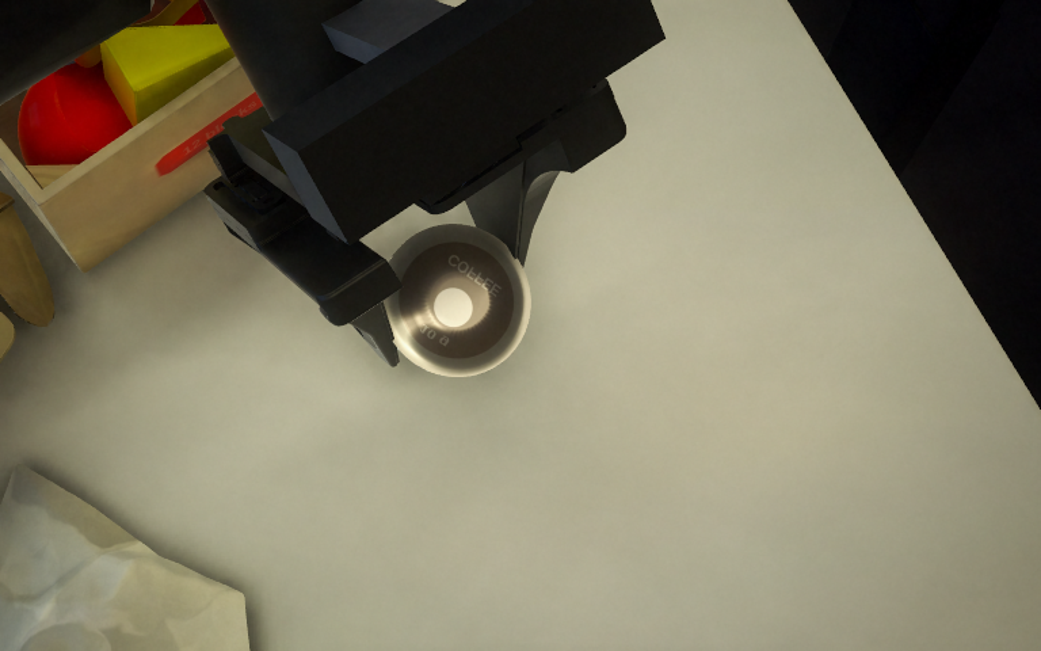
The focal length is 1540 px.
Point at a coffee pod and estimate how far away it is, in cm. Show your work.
Position in the image: (458, 292)
Edges: (457, 224), (457, 376)
Size in pixels = 376 - 224 = 152 px
True size ~ 5.0 cm
Distance from the camera = focal length * true size / size in pixels = 1540 * 5.0 / 152 = 50.7 cm
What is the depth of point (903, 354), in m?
0.558
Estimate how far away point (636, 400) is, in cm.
54.8
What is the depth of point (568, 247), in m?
0.567
